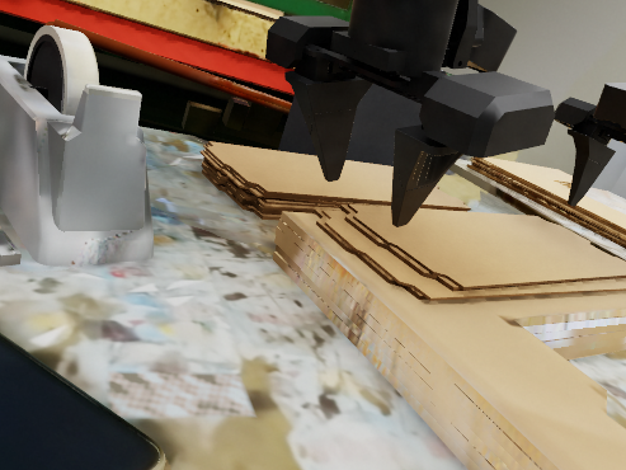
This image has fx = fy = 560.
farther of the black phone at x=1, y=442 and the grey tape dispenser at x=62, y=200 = the grey tape dispenser
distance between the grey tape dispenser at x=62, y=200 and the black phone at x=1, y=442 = 14.9 cm
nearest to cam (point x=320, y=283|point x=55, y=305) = point x=55, y=305
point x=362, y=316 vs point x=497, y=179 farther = point x=497, y=179
